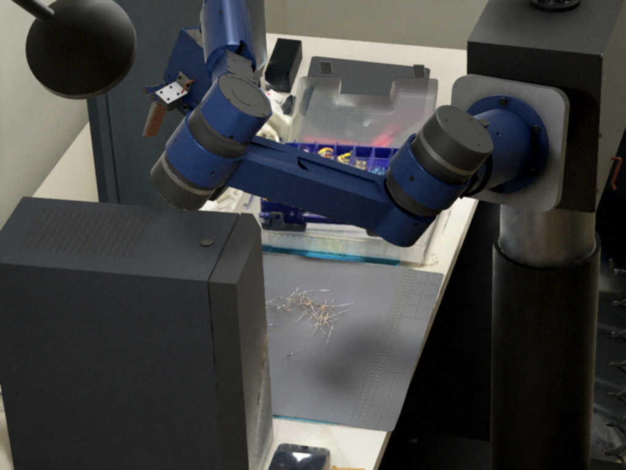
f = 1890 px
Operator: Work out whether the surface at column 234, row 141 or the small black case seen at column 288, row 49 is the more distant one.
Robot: the small black case seen at column 288, row 49
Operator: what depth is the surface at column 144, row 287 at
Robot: 244 centimetres
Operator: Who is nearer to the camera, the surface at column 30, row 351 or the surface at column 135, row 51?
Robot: the surface at column 135, row 51
